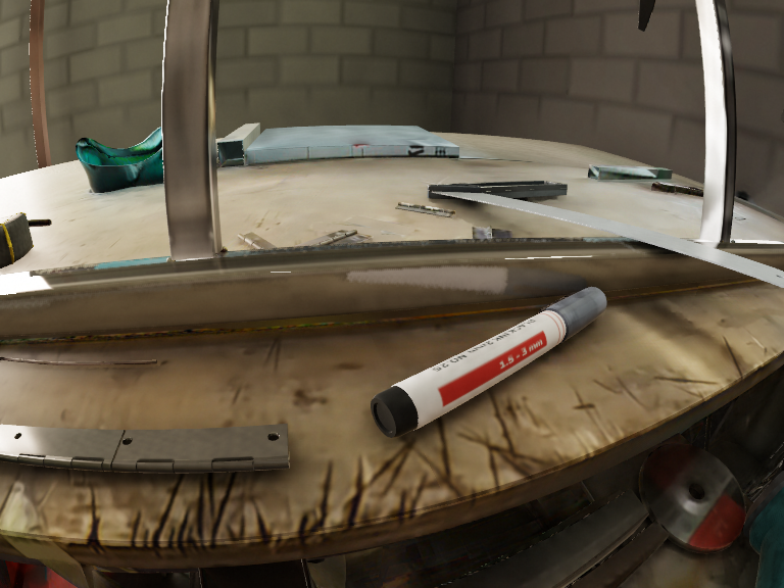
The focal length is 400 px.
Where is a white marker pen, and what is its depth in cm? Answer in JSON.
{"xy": [423, 390], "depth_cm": 12.5}
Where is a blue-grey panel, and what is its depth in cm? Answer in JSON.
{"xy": [272, 151], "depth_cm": 60.8}
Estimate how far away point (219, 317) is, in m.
0.16
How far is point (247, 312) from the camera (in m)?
0.17
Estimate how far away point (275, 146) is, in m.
0.64
